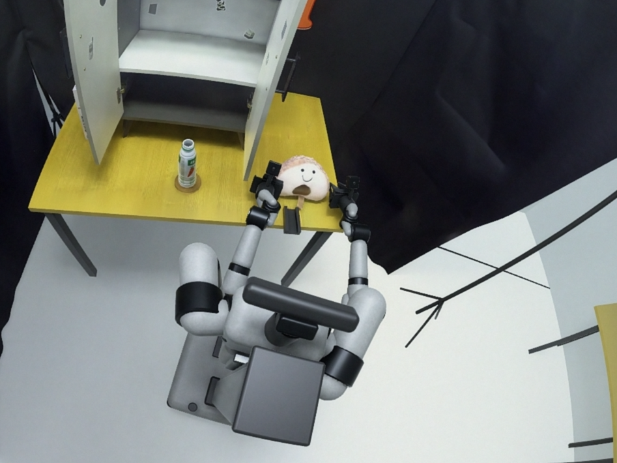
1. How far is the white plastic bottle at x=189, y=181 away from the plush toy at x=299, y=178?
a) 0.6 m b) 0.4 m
b) 0.4 m
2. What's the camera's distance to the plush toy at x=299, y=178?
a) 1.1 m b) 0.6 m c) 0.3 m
a) 1.1 m
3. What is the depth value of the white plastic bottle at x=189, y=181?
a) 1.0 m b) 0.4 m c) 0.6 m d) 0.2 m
a) 1.0 m
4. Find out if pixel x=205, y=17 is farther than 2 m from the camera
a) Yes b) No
b) No
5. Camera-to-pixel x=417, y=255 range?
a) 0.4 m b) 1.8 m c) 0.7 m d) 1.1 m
b) 1.8 m
